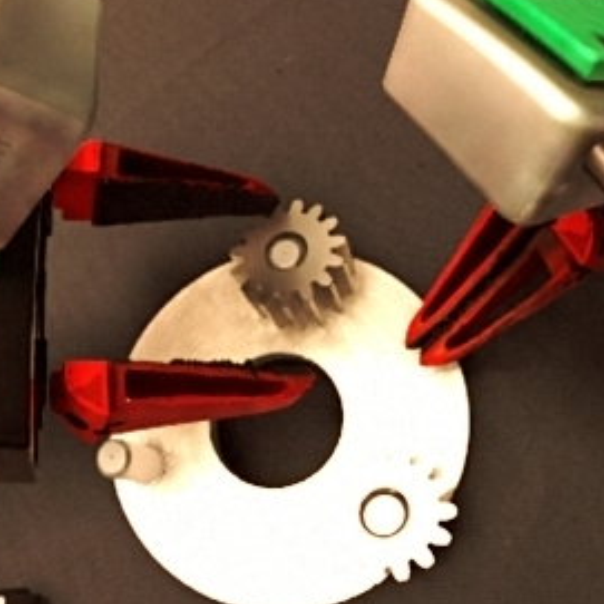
In the depth comparison of the silver gear @ (286, 290) and the spot at (569, 23), the closer one is the spot at (569, 23).
The camera's distance to the spot at (344, 125) is greater than its distance to the spot at (313, 602) by 80 mm.
From the lens, the spot at (159, 279) is about 241 mm away.
The segment joining the spot at (569, 23) and the silver gear @ (286, 290) has a length of 128 mm.
Looking through the camera, the spot at (226, 596) is about 176 mm away.
The real-world distance between the spot at (313, 602) and the spot at (330, 232) is approximately 128 mm.
The camera sees the spot at (330, 232) at a depth of 194 mm.
The spot at (455, 536) sits 176 mm from the camera.
